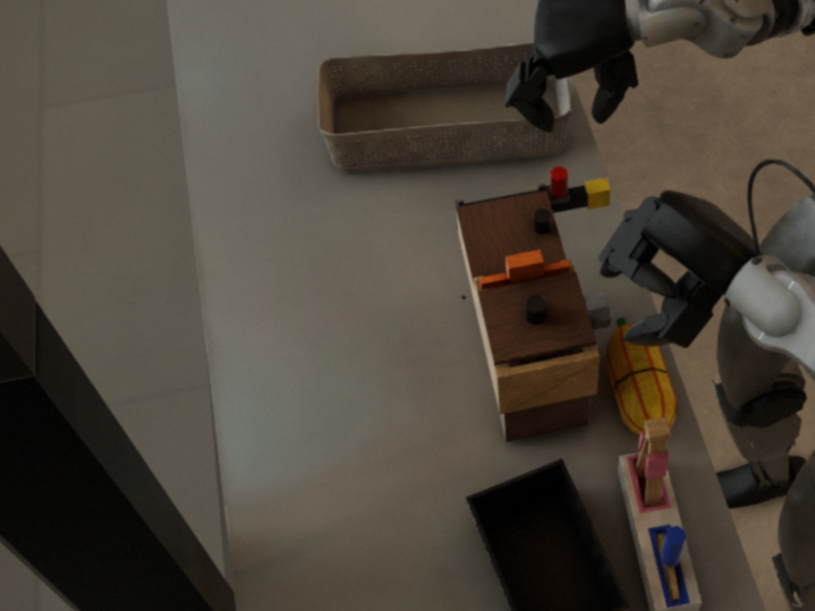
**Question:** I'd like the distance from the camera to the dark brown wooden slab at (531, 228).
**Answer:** 1007 mm.

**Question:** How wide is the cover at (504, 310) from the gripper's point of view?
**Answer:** 80 mm.

